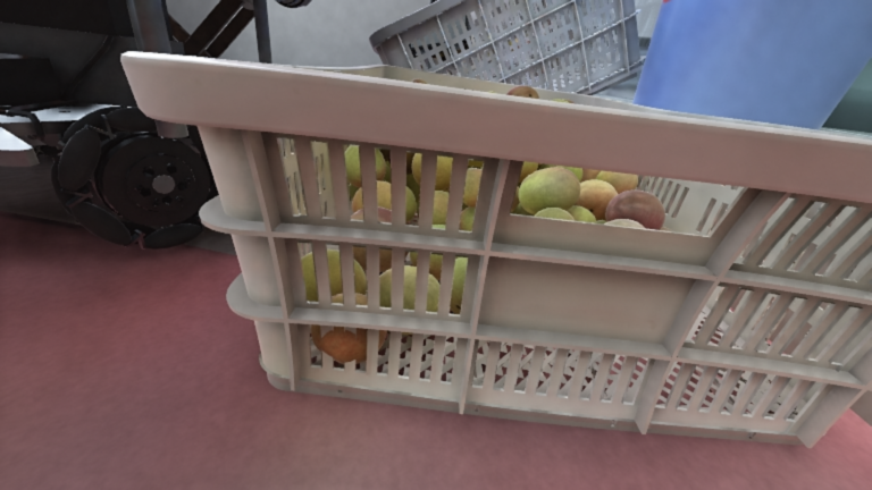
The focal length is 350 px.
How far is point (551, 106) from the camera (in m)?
0.115
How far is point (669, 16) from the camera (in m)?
0.533
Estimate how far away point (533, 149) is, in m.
0.126
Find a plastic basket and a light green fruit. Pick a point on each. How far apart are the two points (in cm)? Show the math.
Plastic basket: at (645, 282), depth ≈ 18.3 cm
Light green fruit: at (543, 180), depth ≈ 34.7 cm
Gap in the image plane ≈ 8.4 cm
Depth gap = 34.7 − 18.3 = 16.4 cm
Distance = √(gap in the image plane² + depth gap²) = √(8.4² + 16.4²) = 18.4 cm
